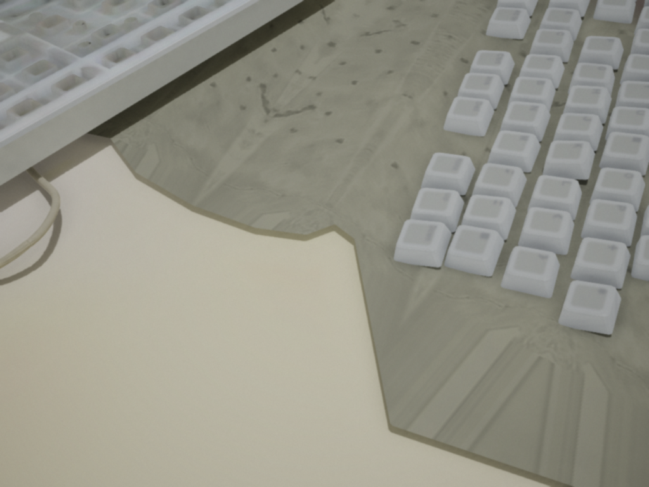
[INFO] farther object (pixel (x=208, y=76) | the white keycap located at (x=475, y=259)): pixel (x=208, y=76)
[INFO] farther object (pixel (x=551, y=89) | pixel (x=366, y=257)): pixel (x=551, y=89)
[INFO] estimated depth of pixel (x=114, y=98): 35 centimeters
